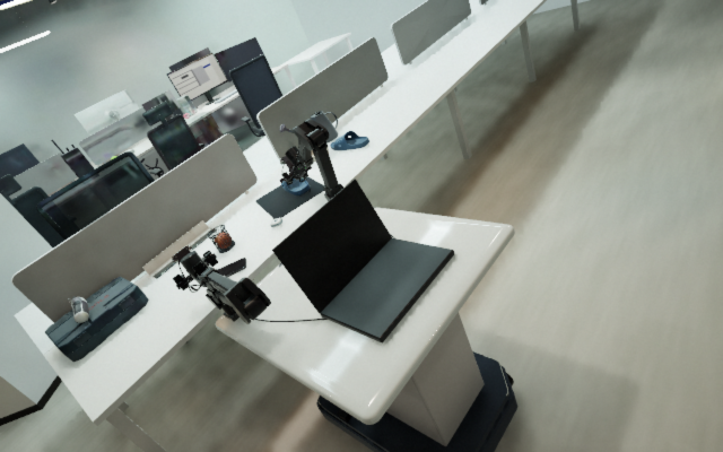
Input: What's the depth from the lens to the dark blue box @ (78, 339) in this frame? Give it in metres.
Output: 1.67
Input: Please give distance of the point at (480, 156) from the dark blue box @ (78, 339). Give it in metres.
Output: 2.82
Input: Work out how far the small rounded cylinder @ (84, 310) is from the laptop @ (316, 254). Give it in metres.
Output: 1.07
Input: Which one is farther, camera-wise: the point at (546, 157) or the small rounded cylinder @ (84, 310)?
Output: point at (546, 157)
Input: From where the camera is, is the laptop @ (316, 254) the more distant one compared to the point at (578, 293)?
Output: no
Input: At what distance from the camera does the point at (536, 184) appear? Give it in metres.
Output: 2.77
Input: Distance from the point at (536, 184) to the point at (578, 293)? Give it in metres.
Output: 1.00
